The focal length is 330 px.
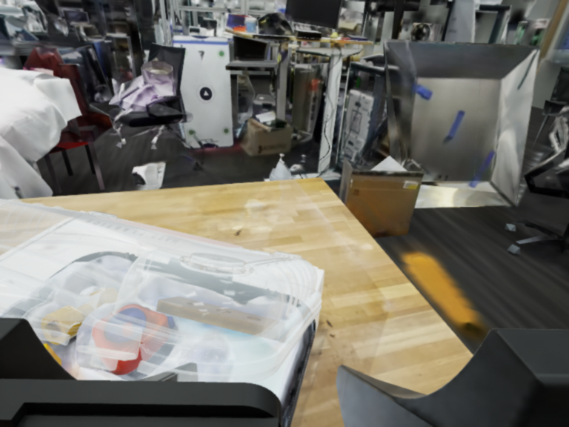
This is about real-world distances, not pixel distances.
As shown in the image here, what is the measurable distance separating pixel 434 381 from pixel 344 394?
1.229ft

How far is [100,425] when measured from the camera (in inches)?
1.44

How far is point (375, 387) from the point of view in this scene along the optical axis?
0.342 ft

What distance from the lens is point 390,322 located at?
51.8 centimetres

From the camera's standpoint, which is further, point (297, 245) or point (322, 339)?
point (297, 245)

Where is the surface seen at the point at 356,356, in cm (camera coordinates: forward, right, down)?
(46.0, 10.2, 20.2)

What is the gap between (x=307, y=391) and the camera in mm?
414

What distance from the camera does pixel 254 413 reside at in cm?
3.8

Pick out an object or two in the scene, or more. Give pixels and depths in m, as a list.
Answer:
- clear tool case (116, 286): 0.173 m

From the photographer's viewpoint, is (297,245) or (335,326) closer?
(335,326)

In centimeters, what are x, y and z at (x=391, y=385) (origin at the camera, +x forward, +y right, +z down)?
(10.7, 3.5, 5.6)

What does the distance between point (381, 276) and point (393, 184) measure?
1.343 m

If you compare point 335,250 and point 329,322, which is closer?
point 329,322

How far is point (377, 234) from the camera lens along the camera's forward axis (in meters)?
2.009

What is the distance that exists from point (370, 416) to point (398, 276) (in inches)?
21.39

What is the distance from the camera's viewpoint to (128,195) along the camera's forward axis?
0.835 metres

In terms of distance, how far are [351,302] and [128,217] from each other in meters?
0.525

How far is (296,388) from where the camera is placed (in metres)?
0.266
